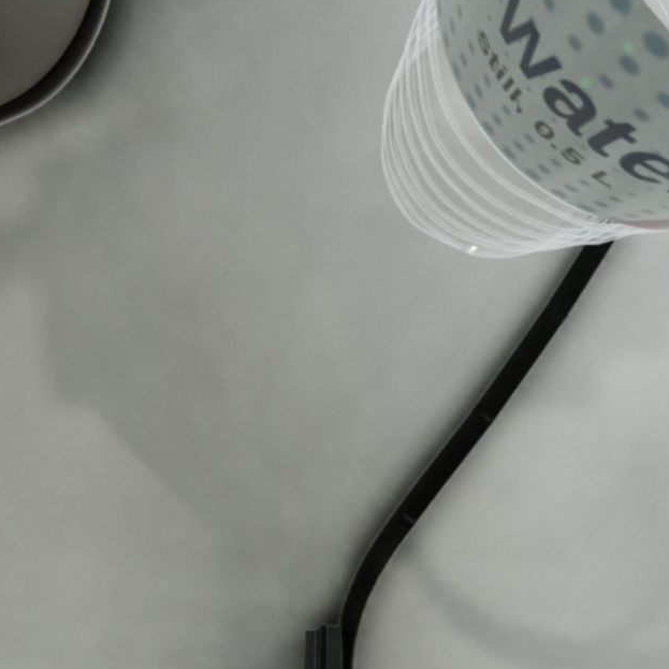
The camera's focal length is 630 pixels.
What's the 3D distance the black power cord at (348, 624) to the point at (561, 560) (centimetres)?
My estimate is 6.5 centimetres.

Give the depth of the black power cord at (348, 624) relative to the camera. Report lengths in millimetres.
Roughly 179 millimetres from the viewpoint.

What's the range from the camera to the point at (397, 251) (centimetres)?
Around 17.8 centimetres.

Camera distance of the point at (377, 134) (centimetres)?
I'd estimate 17.5 centimetres.

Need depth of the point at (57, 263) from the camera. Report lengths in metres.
Close to 0.176 metres.

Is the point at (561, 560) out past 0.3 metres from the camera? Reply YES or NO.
NO.

